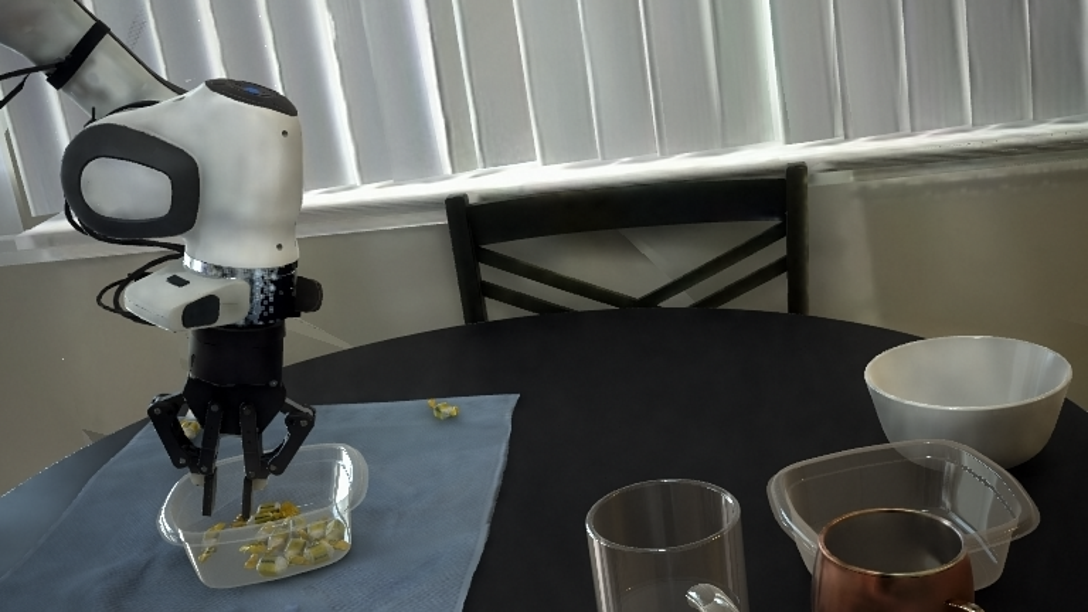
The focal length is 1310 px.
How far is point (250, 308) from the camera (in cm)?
100.4
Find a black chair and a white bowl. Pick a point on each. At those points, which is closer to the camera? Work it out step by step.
Black chair: pixel (615, 204), depth ≈ 166.7 cm
White bowl: pixel (968, 391), depth ≈ 115.0 cm
Compare the depths: 115.0 < 166.7
Answer: white bowl
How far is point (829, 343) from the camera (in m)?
1.388
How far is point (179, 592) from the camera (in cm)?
104.3
